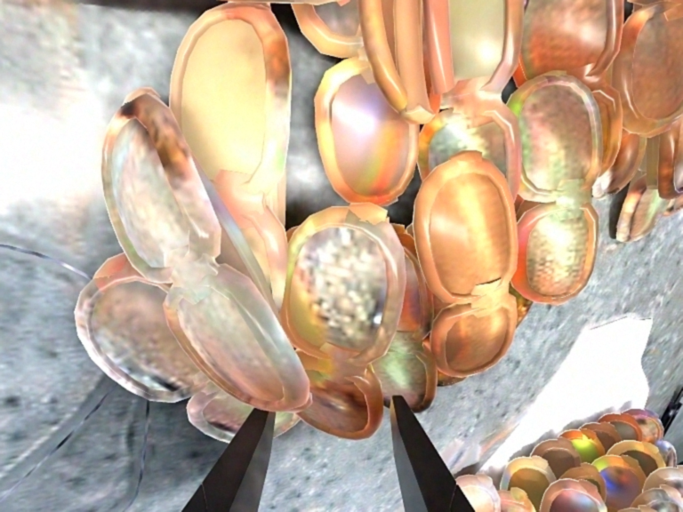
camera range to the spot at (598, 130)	0.129 m
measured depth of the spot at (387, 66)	0.081 m
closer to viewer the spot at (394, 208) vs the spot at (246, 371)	the spot at (246, 371)
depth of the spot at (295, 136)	0.116 m
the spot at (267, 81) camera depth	0.080 m
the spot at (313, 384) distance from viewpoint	0.112 m
